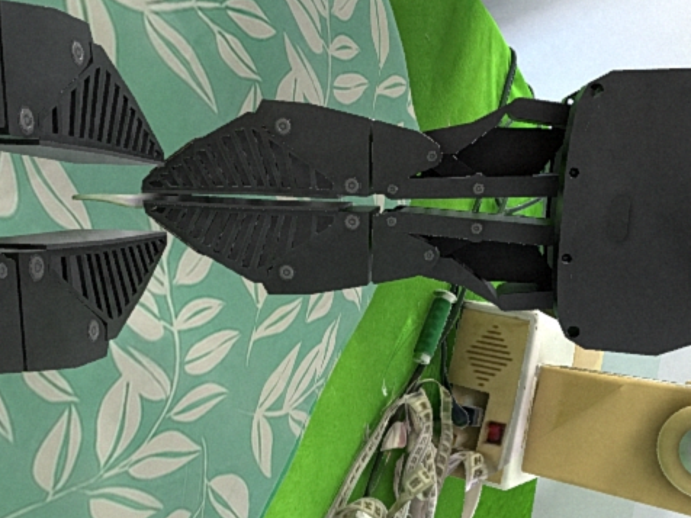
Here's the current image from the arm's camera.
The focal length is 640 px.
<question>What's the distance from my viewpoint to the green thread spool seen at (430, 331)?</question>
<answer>about 53.9cm</answer>
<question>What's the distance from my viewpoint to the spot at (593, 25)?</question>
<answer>about 129.3cm</answer>
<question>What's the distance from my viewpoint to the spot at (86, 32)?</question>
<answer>about 15.9cm</answer>
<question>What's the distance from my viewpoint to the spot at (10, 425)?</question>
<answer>about 24.9cm</answer>
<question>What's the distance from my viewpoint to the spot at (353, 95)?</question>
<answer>about 42.2cm</answer>
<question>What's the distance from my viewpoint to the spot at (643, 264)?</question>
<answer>about 17.6cm</answer>
